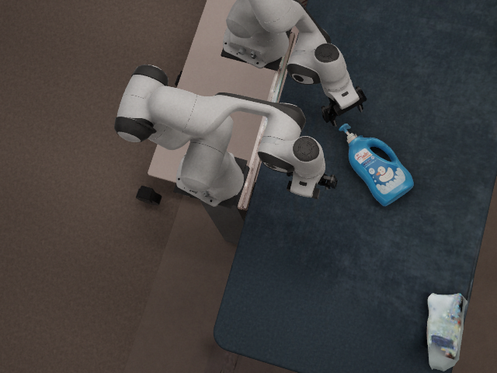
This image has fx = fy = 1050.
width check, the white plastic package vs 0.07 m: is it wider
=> Yes.
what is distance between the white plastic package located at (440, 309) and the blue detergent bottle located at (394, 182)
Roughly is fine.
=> 0.4 m.
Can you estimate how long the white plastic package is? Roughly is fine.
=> 0.2 m.
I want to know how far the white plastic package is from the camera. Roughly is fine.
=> 3.2 m.
